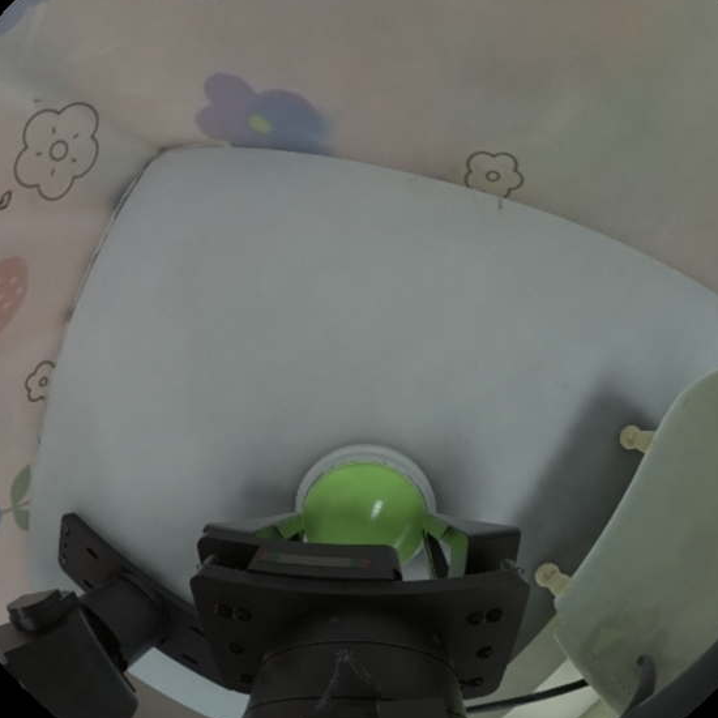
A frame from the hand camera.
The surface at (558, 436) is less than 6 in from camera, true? no
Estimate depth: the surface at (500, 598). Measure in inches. I'd estimate 3.0 in.
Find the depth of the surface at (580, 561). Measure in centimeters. Estimated at 18.4 cm.
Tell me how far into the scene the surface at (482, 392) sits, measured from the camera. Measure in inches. It's 8.2 in away.
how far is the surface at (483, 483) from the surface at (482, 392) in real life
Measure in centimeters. Roughly 6.0 cm.
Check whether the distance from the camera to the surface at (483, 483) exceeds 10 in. no
